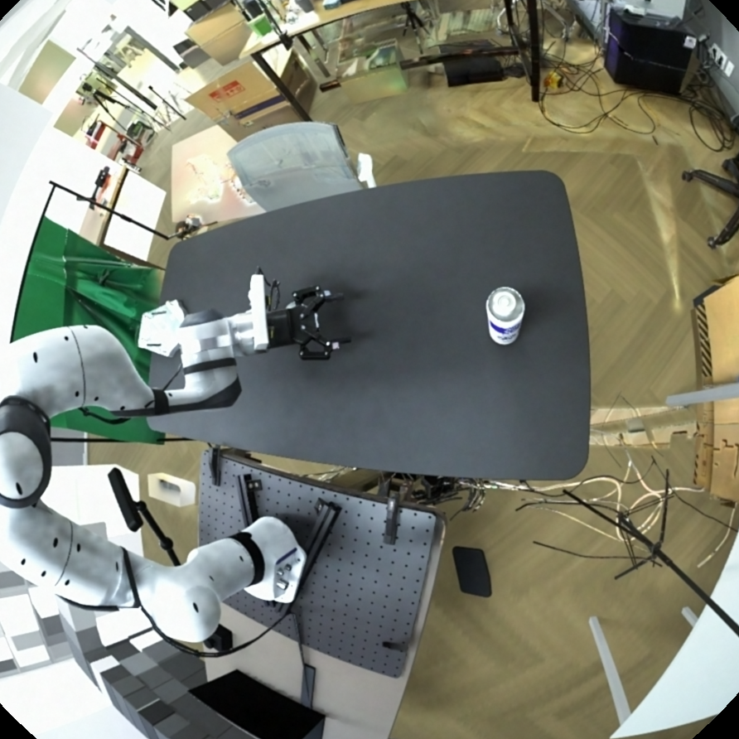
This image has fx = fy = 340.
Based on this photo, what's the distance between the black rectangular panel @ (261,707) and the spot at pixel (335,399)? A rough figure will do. 0.95 m
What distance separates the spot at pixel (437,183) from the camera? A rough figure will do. 0.73 m
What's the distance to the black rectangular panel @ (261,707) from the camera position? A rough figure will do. 0.61 m
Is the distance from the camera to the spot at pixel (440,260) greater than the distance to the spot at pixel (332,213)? no
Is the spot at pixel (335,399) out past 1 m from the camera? no
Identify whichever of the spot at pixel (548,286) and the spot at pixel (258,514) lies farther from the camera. the spot at pixel (258,514)
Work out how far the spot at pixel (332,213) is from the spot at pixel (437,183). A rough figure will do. 0.28 m
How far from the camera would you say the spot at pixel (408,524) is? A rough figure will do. 0.65 m
